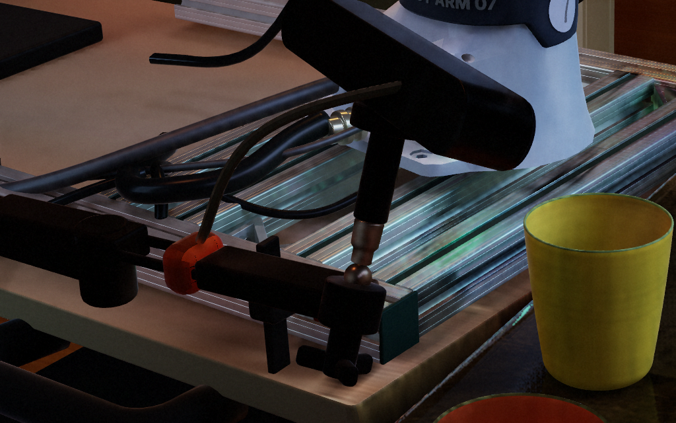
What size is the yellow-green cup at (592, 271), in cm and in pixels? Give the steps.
True size ≈ 10.5 cm
Edge pixels: (579, 388), (602, 192)
Size in pixels = √((602 - 579)² + (388 - 192)²) = 197 px
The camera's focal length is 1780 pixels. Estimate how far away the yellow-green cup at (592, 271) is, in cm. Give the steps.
Depth = focal length × true size / size in pixels = 1780 × 10.5 / 197 = 94.9 cm
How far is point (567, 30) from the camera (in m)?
1.27
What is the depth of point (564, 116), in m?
1.29
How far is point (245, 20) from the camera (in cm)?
178.7
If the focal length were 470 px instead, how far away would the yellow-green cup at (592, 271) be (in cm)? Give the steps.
Depth = focal length × true size / size in pixels = 470 × 10.5 / 197 = 25.1 cm
